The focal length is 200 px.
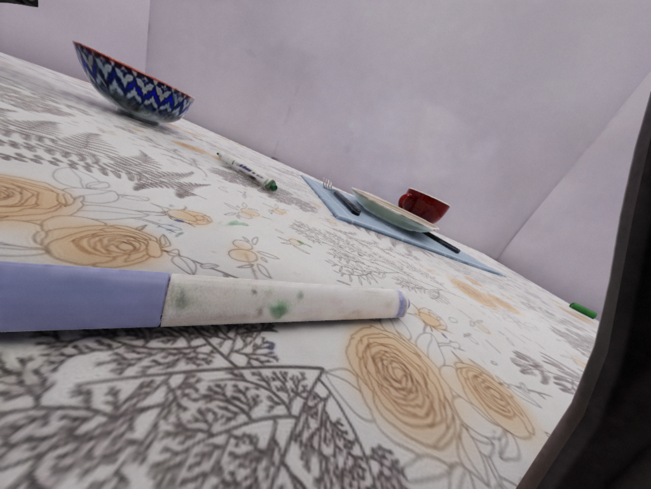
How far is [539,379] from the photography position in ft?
0.336

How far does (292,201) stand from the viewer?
0.226 m

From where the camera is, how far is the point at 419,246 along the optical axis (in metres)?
0.289

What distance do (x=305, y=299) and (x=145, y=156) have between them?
0.613 ft

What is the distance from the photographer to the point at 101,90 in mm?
242

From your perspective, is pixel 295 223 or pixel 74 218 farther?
pixel 295 223

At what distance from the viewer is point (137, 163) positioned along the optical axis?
0.455 feet

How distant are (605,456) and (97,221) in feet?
0.424

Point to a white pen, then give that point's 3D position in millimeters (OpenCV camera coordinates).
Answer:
(320, 304), at (-2, 21, 70)

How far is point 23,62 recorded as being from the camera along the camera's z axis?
0.320 metres

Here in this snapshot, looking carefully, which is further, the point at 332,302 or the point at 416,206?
the point at 416,206

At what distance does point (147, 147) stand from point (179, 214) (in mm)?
141

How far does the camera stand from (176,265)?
0.071 m

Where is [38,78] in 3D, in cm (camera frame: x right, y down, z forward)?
(-36.6, -21.1, 25.8)

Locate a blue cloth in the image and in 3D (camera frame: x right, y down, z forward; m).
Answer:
[370, 222], at (0.066, -0.032, 0.295)

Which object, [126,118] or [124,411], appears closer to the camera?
[124,411]

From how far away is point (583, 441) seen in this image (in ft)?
0.076

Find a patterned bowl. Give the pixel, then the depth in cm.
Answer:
(137,96), 24.6 cm

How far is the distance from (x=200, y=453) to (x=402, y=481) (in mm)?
41

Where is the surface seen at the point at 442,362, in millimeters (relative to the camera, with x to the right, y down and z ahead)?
(48, 48, 83)
